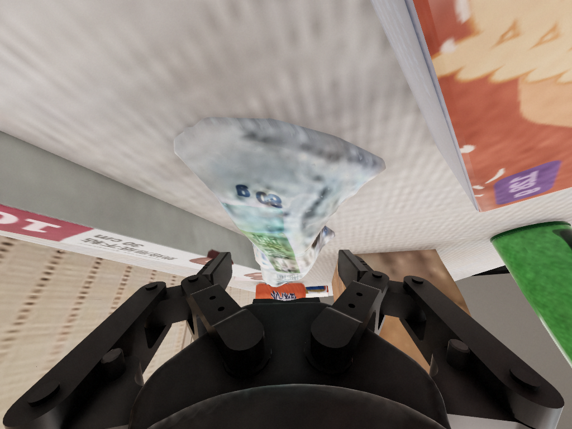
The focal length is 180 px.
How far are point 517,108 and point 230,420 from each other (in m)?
0.079

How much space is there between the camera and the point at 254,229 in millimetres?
134

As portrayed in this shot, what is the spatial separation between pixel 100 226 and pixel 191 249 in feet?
0.196

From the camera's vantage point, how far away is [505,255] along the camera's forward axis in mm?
229

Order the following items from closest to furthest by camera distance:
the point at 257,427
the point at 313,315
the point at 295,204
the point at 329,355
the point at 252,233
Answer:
the point at 257,427 < the point at 329,355 < the point at 313,315 < the point at 295,204 < the point at 252,233

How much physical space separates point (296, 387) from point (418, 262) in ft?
1.095

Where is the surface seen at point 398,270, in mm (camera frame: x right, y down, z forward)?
(174, 86, 282)

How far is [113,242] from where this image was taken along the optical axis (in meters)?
0.127

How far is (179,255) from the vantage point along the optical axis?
159 mm

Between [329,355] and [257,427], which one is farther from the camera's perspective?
[329,355]

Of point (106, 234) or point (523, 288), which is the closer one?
point (106, 234)

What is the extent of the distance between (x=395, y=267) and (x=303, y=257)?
0.200 m

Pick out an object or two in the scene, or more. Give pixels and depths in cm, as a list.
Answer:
- light blue crumpled packet (286, 215): 11.9 cm

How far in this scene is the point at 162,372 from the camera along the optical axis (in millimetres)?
53

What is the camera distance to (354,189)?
4.95 inches

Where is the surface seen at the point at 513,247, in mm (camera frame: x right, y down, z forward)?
(274, 40, 219)

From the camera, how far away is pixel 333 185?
0.368 ft

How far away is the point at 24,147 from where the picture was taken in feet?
0.312
